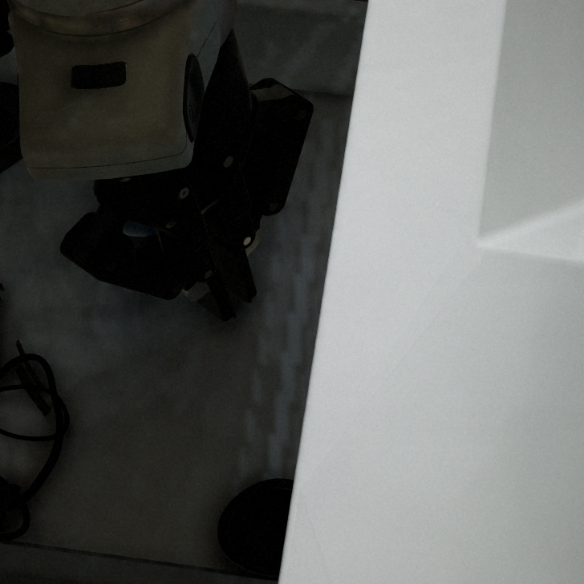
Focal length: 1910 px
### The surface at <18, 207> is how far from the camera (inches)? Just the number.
37

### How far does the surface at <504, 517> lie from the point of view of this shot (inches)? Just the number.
24

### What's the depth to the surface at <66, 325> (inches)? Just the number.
36

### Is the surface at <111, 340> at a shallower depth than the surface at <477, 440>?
no

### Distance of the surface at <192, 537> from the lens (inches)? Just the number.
34

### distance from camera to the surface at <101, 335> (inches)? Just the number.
36

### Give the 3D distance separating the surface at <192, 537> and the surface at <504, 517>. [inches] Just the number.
11

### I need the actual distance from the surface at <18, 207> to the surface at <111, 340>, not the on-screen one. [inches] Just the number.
3

